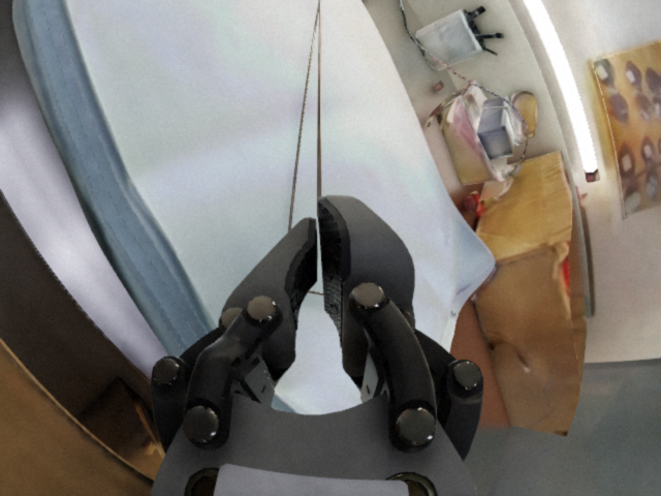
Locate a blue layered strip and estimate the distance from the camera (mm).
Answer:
(81, 116), 111 mm

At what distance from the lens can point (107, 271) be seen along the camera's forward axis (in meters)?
0.130

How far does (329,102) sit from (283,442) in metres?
0.228

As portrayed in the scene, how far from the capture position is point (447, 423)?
2.64 inches

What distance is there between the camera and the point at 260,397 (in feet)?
0.274

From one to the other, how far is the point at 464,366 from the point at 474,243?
0.305 meters

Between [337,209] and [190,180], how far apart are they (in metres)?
0.089

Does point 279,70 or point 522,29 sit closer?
point 279,70

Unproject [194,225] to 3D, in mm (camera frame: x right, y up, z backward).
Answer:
(-63, 10, -142)

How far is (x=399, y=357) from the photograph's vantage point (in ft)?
0.216

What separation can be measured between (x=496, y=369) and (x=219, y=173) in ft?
1.645

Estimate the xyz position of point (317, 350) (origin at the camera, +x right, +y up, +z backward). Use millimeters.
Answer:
(-7, -58, -180)

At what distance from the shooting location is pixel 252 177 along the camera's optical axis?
0.562ft

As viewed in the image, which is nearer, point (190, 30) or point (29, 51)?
point (29, 51)

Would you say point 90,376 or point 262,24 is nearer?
point 262,24

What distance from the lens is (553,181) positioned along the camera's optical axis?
35.6 centimetres

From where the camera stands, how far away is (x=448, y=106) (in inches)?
15.38

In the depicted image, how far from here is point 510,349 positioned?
1.355 ft
